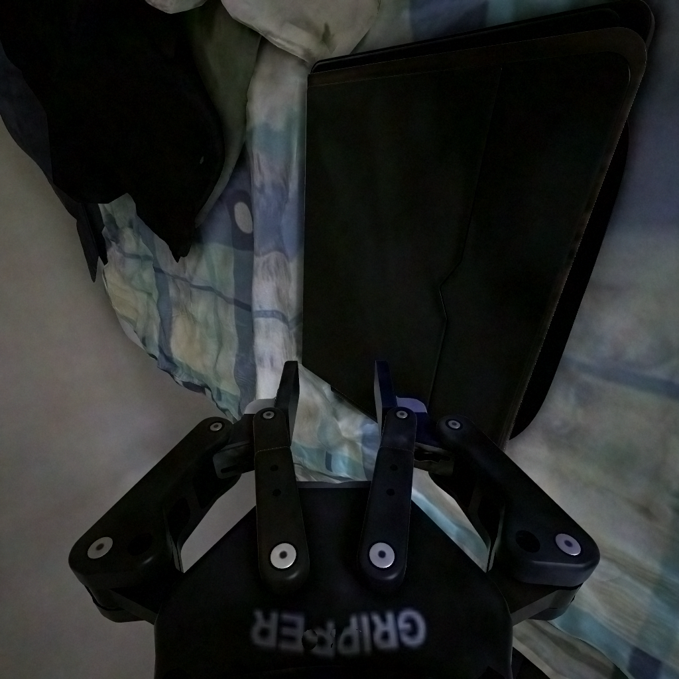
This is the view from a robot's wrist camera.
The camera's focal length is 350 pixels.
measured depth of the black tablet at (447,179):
9in
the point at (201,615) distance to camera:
3in
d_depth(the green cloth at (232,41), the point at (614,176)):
5in
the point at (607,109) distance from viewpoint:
6in
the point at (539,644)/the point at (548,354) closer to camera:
the point at (548,354)
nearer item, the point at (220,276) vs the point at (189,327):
the point at (220,276)
